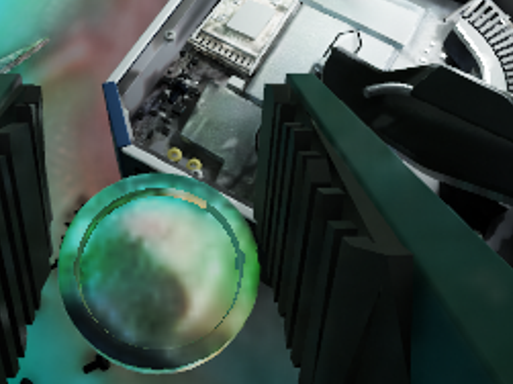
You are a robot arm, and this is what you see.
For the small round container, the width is 31 millimeters.
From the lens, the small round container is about 85 millimeters away.
